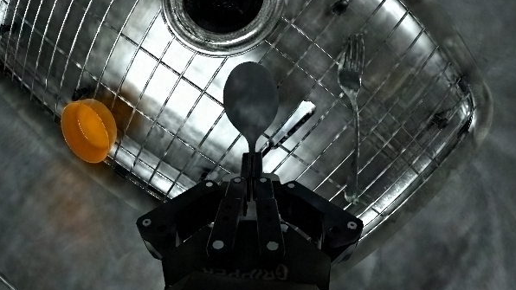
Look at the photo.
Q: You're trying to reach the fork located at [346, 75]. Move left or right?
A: right
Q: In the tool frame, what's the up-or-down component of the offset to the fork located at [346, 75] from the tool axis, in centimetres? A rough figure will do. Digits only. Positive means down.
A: -7
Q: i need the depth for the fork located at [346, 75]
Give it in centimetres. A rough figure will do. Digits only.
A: 21
